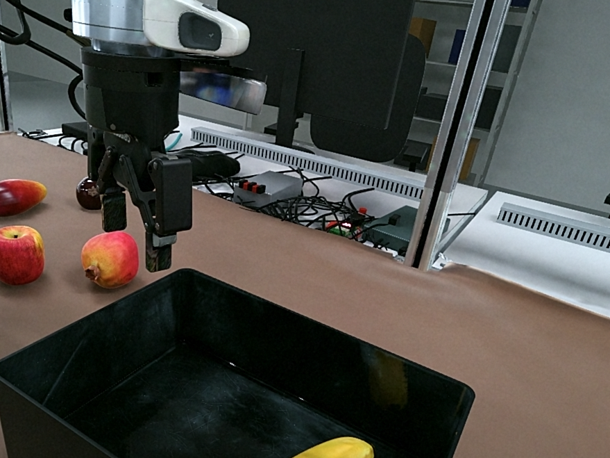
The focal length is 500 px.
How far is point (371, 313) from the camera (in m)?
0.72
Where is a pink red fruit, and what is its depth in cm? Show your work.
Location: (109, 260)
Endpoints: (82, 264), (138, 256)
Apparent size = sqrt((138 - 82)**2 + (264 - 256)**2) = 57 px
Actual size ~ 7.5 cm
Distance from the camera = focal length * actual size / apparent size = 500 * 7.5 / 57 = 65.8 cm
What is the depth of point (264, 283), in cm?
76.0
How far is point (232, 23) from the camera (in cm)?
35.1
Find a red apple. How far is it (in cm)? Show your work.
Location: (12, 261)
Endpoints: (14, 226), (14, 285)
Apparent size = 285 - 226 = 59 px
Actual size ~ 8.1 cm
Distance from the camera = focal length * actual size / apparent size = 500 * 8.1 / 59 = 68.6 cm
